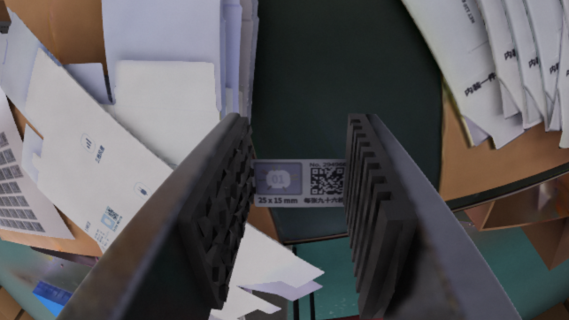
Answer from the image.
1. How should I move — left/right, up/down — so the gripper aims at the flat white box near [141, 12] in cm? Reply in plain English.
Just 7.1cm to the left and 4.2cm up.
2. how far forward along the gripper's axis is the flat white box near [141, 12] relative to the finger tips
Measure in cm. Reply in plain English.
The flat white box near [141, 12] is 4.7cm ahead.
